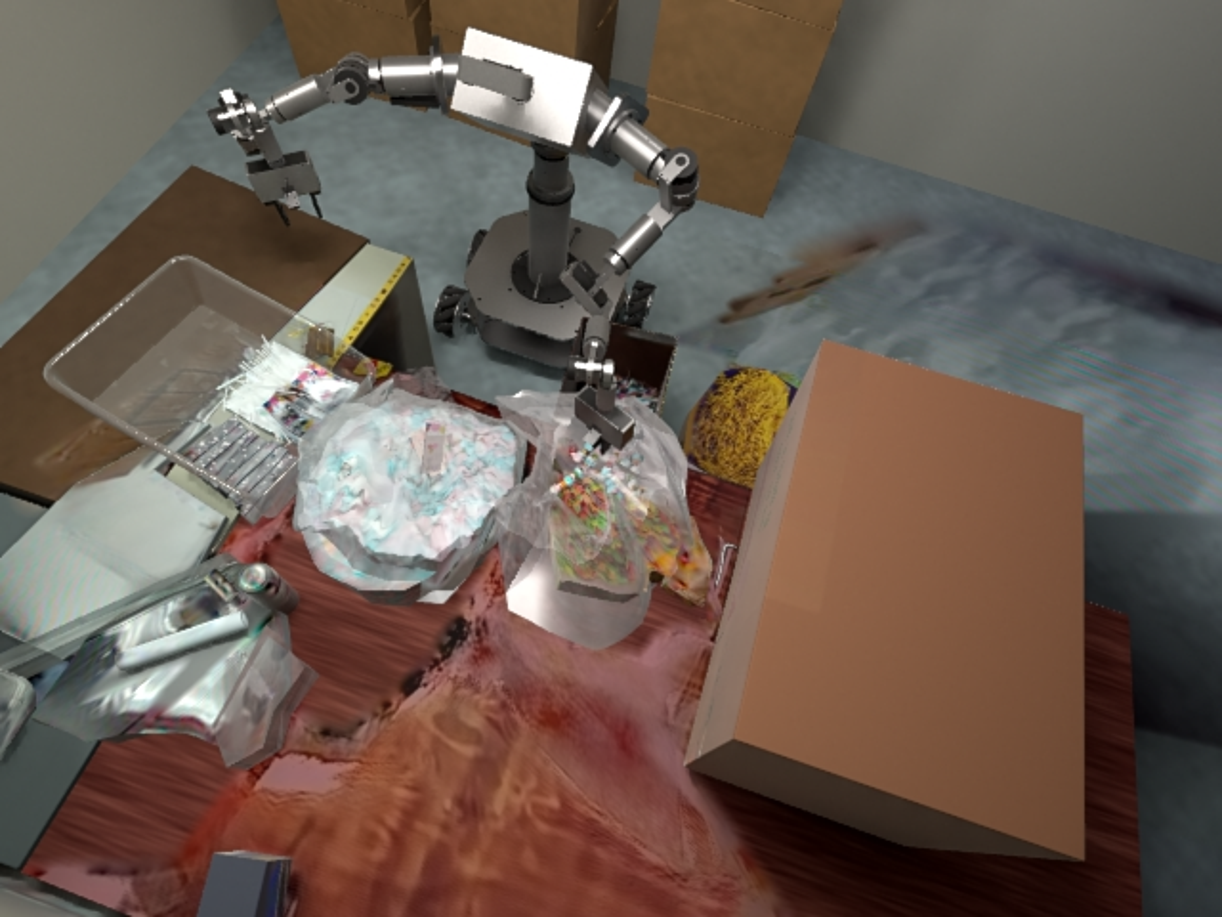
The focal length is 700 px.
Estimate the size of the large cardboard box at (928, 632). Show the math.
Physical size ≈ 82.1 cm
Edges: (877, 836), (991, 388)
Size in the image = sqrt((991 - 877)^2 + (836 - 388)^2) = 462 px
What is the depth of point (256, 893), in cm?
117.5
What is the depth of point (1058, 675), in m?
1.03
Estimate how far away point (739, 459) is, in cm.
224.2
